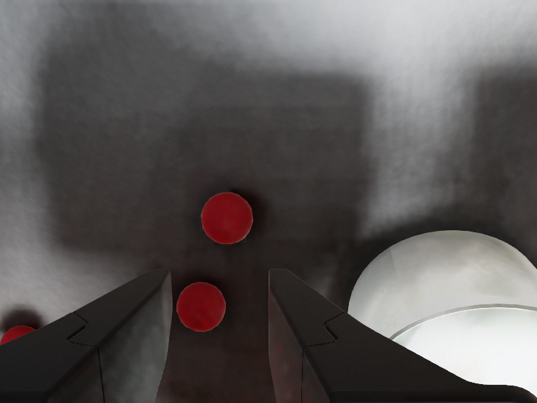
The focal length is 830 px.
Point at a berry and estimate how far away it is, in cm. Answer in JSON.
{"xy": [196, 301], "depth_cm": 21.3}
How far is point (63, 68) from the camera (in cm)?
19.6
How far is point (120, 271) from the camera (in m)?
0.22
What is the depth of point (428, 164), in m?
0.21
